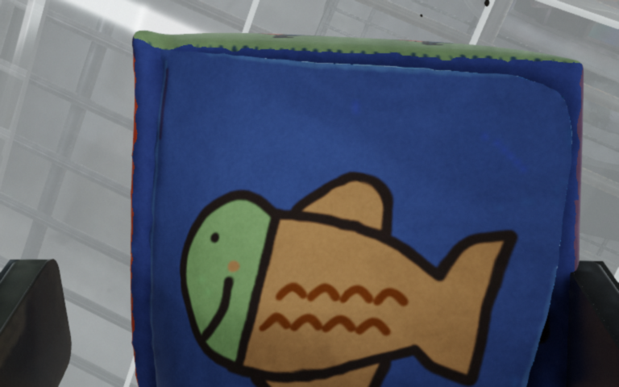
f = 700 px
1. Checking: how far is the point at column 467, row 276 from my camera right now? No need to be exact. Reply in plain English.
The distance between the lens and the point at column 467, row 276 is 11 cm.
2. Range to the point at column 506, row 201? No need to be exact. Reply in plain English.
Measured from the camera, the point at column 506, row 201 is 11 cm away.
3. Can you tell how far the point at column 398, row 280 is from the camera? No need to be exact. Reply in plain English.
The point at column 398, row 280 lies at roughly 11 cm from the camera.
